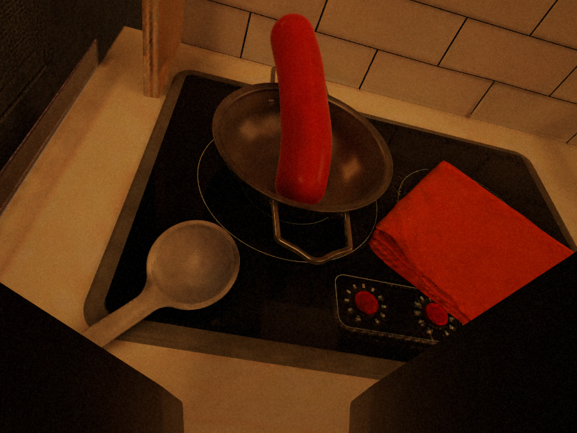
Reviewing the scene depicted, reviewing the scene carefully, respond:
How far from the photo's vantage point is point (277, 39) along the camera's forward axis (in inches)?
8.62

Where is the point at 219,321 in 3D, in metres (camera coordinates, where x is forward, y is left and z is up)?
(0.162, 0.030, -0.044)

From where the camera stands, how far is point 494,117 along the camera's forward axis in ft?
1.130

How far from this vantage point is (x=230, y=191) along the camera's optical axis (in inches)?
8.26

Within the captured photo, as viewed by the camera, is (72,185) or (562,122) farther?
(562,122)

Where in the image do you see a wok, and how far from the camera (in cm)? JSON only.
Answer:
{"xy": [242, 135], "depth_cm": 22.6}

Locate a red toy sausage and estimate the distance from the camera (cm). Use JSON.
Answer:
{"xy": [311, 128], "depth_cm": 19.8}

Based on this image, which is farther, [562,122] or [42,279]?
[562,122]

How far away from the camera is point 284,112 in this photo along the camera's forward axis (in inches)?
8.18

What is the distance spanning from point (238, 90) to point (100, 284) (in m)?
0.126

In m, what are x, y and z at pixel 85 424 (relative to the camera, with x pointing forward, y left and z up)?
(0.038, 0.021, -0.021)

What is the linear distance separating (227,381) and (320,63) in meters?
0.167

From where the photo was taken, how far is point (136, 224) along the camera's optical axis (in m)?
0.180

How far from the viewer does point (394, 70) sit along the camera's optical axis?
31.3 centimetres

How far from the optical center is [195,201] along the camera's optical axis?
199 mm

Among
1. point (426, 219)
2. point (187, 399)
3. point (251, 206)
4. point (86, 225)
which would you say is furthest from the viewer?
point (426, 219)

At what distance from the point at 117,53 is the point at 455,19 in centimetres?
23.7

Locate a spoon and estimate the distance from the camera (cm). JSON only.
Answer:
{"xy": [182, 276], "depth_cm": 16.7}

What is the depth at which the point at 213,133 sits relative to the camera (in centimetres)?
19.0

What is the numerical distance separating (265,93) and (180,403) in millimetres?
190
